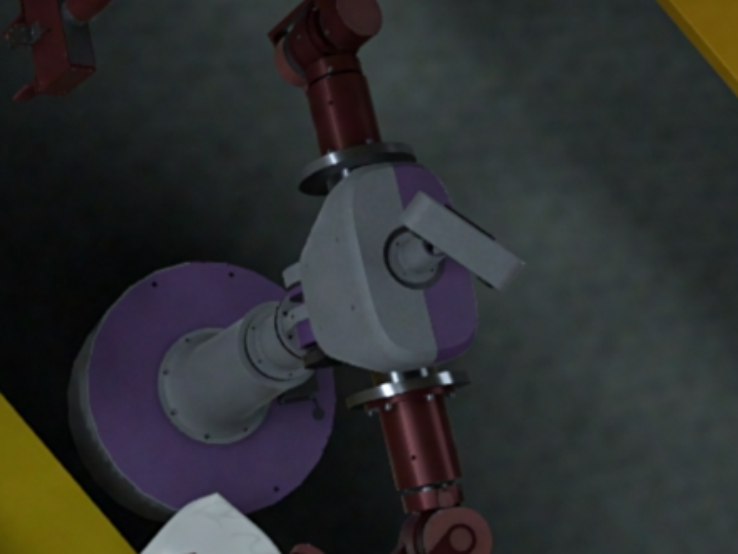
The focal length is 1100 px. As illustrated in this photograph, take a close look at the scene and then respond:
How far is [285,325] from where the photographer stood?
1.79 m

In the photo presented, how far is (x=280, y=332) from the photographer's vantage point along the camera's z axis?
1.80 meters

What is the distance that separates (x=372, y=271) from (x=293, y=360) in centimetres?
45.4

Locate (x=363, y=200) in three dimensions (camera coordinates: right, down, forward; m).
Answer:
(-0.010, -0.102, 1.497)

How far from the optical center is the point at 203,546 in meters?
2.01

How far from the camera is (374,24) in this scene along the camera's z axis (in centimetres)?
160.8

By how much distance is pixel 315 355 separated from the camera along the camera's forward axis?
170.3 centimetres

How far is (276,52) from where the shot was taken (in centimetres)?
169.7

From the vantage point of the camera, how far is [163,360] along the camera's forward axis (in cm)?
229.9

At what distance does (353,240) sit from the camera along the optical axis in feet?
4.85

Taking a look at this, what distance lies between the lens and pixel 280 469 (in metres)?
2.35

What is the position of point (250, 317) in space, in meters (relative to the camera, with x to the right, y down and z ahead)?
(-0.216, 0.073, 1.969)

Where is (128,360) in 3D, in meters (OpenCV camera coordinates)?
(-0.510, 0.177, 2.276)
